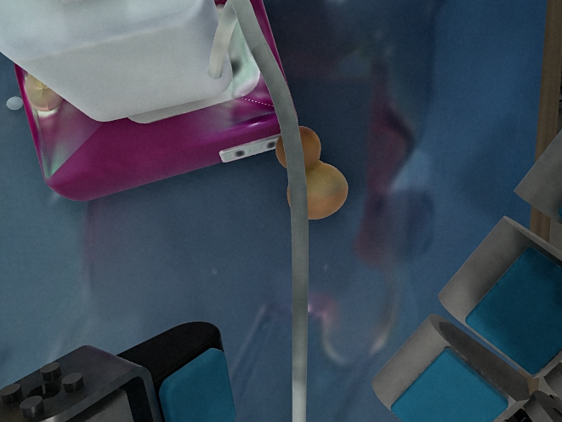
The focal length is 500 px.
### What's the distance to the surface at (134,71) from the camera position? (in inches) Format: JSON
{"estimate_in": 5.8}

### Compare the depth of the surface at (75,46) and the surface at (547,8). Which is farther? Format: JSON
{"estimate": "surface at (547,8)"}

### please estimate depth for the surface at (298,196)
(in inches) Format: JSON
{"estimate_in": 3.7}

